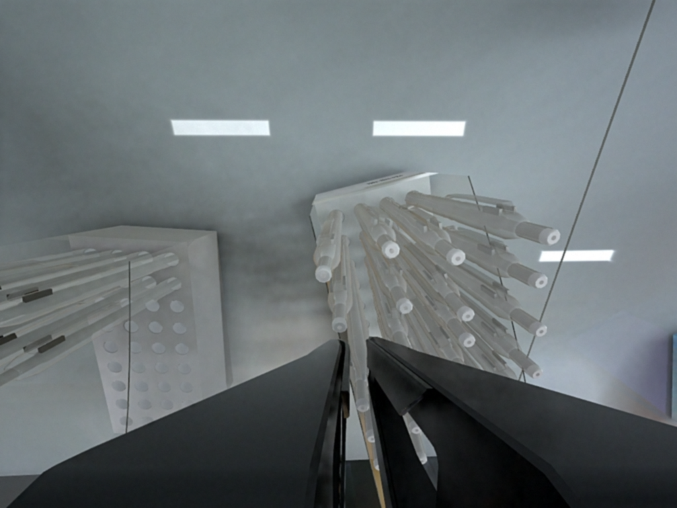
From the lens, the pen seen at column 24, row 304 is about 3.2 inches away.
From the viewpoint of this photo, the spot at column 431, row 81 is 6.5 inches away.
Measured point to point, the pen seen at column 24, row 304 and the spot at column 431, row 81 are 9.4 inches apart.
